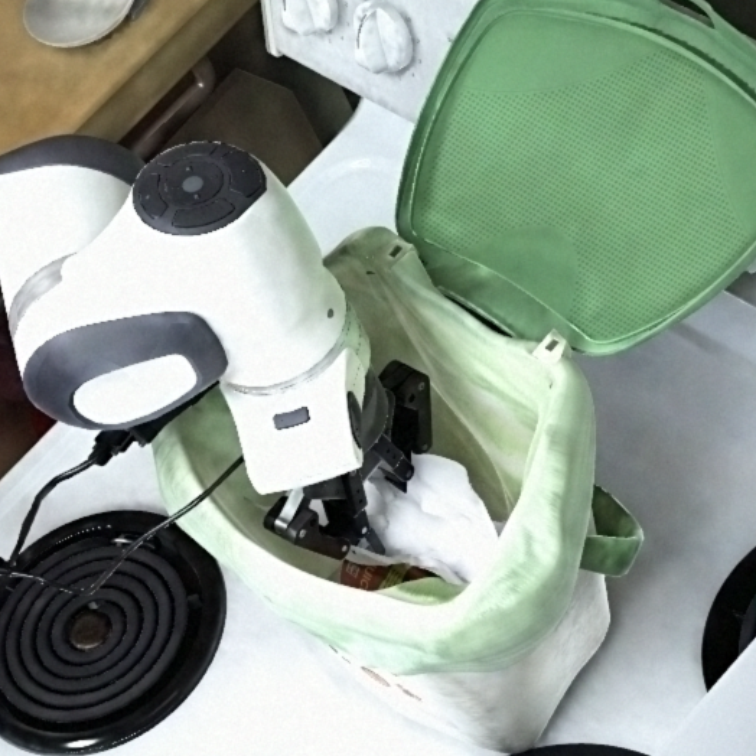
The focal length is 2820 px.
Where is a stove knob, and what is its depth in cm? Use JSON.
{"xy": [318, 13], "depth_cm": 193.6}
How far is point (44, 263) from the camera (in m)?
1.547
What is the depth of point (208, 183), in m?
1.500
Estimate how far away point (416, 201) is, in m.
1.751
